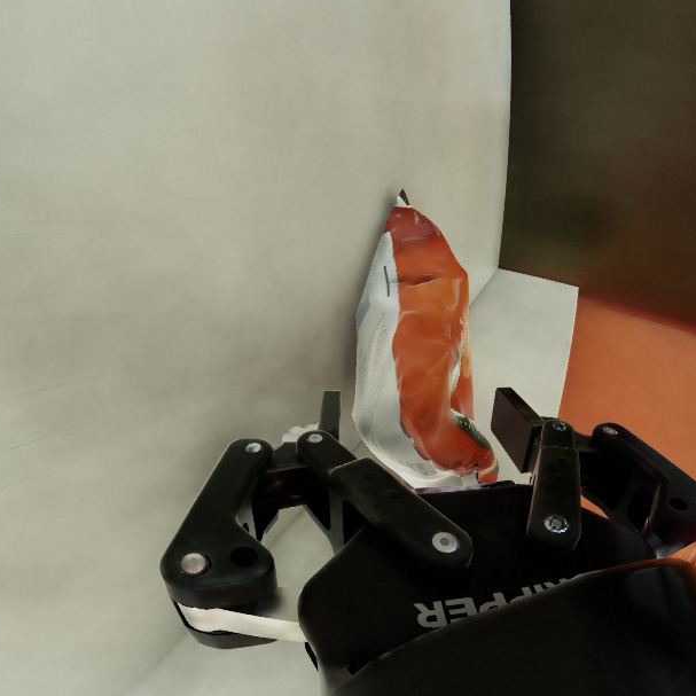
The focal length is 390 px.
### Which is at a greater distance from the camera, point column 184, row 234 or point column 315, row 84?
Point column 315, row 84

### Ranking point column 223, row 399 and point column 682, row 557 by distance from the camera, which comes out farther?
Point column 223, row 399

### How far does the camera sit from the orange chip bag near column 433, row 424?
About 4.2 in

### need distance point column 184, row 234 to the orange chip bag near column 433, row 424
About 3.4 in

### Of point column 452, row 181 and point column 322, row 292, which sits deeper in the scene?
Point column 452, row 181

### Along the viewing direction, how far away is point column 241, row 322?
About 4.7 in

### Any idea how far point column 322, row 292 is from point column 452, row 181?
About 6.0 in

